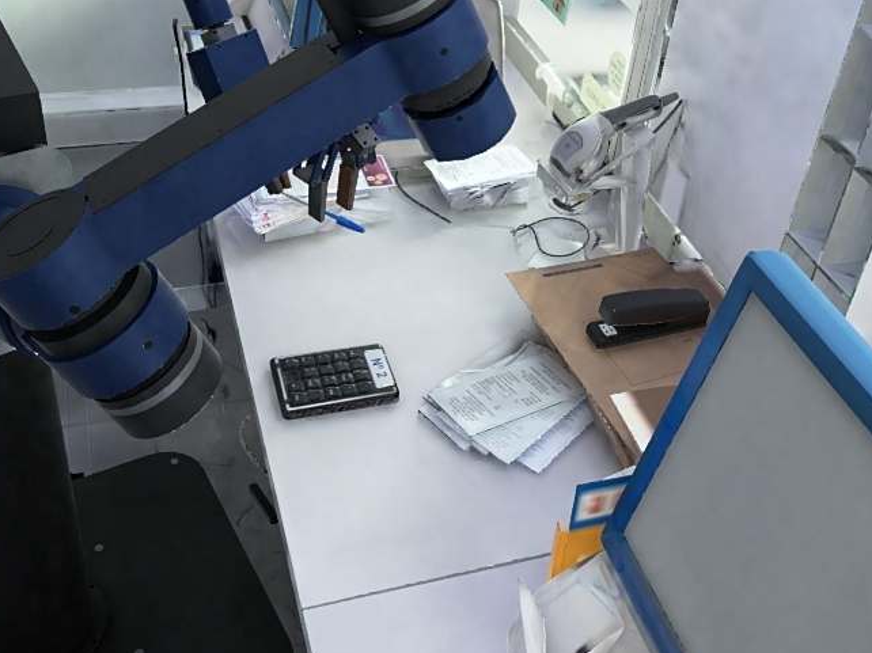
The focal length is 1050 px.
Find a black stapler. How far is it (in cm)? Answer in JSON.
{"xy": [637, 319], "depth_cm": 123.8}
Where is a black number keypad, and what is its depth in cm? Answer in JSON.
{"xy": [364, 383], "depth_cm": 123.5}
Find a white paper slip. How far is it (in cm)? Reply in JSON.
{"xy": [549, 388], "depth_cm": 125.8}
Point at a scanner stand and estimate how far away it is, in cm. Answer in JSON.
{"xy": [621, 215], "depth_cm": 150.5}
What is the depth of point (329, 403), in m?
1.207
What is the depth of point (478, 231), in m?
1.544
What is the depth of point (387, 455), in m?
1.170
